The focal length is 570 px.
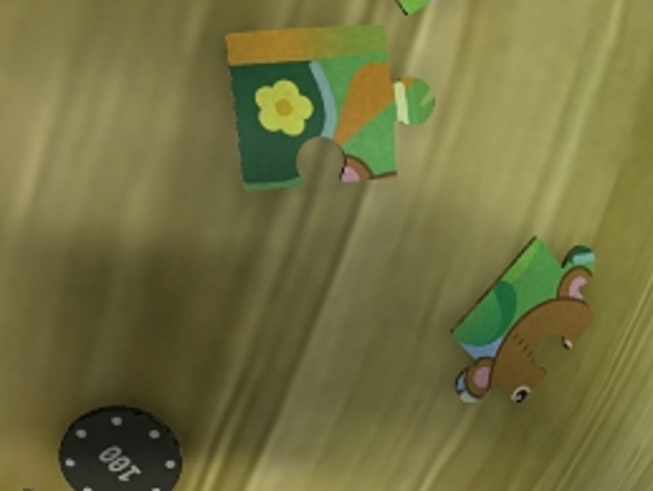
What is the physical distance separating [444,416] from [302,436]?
49 mm

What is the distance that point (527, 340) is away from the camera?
0.181 metres

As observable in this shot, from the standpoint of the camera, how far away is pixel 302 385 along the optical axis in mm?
168

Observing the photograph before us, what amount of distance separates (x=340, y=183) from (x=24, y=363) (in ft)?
0.340

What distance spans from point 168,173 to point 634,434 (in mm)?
207

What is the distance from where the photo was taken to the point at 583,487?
212 mm

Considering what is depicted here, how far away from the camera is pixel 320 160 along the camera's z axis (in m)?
0.153

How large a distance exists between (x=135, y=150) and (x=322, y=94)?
50mm

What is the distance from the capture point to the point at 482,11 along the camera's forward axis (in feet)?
0.502

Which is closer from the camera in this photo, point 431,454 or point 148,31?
point 148,31

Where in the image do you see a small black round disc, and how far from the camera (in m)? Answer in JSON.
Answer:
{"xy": [107, 469], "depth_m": 0.156}

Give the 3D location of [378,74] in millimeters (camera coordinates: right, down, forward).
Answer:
(15, -45, 148)

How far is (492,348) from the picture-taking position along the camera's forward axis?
7.00 inches

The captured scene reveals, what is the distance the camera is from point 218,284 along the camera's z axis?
6.07 inches

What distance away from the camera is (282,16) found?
0.141 meters

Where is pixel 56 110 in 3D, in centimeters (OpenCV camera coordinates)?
(-6.6, -3.7, 13.2)
